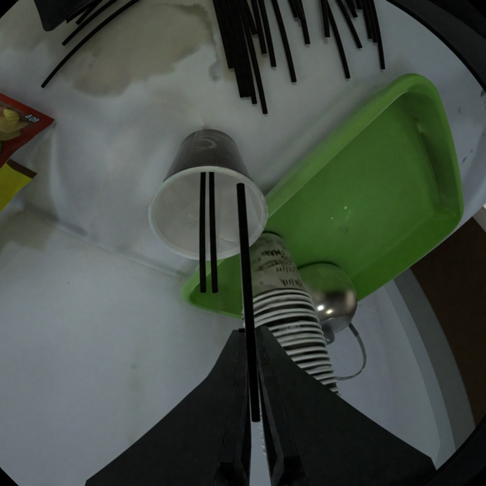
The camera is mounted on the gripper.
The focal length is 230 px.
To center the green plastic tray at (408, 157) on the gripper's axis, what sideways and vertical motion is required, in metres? The gripper should go 0.190 metres to the right and 0.087 metres up.
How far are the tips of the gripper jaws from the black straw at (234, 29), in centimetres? It's 19.2 centimetres.
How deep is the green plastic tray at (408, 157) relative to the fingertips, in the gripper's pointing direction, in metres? Around 0.149 metres forward.
